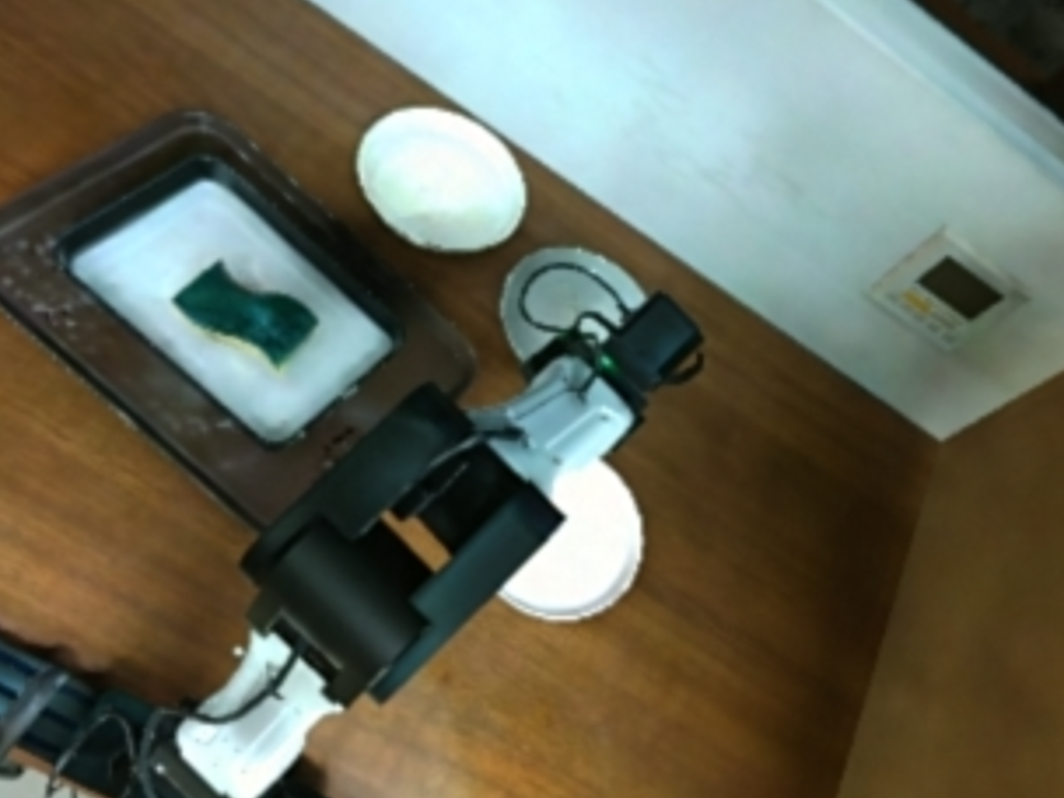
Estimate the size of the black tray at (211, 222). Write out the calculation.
Actual span ≈ 26.5 cm
Edges: (123, 198), (343, 398)
Span in pixels = sqrt((343 - 123)^2 + (398 - 198)^2) = 297 px
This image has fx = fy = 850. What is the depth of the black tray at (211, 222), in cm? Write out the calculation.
Distance = focal length * actual span / span in pixels = 850 * 26.5 / 297 = 75.8 cm
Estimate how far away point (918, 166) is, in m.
0.837
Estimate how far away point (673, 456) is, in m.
0.968
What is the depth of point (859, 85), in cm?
79.6
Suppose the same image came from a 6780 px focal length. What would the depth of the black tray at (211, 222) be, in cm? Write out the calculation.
Distance = focal length * actual span / span in pixels = 6780 * 26.5 / 297 = 604.9 cm
